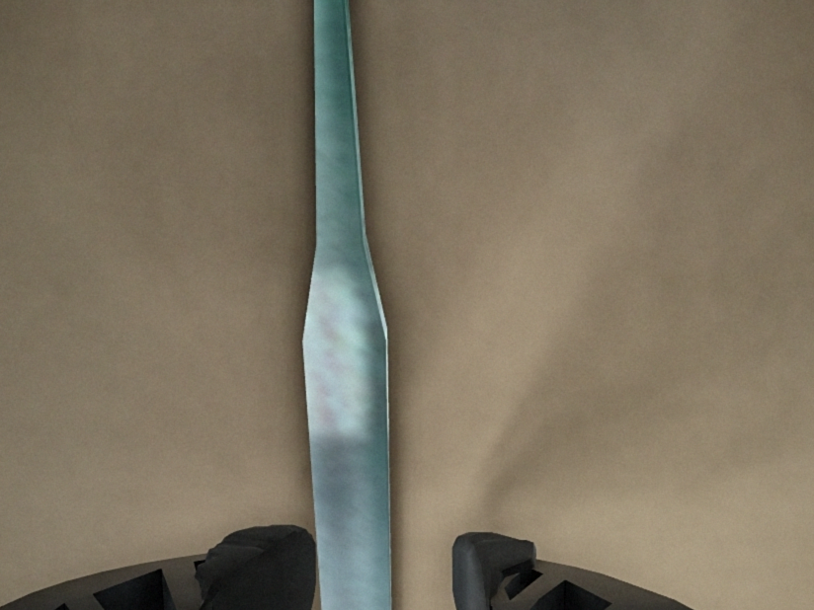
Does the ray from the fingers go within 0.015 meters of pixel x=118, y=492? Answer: nope
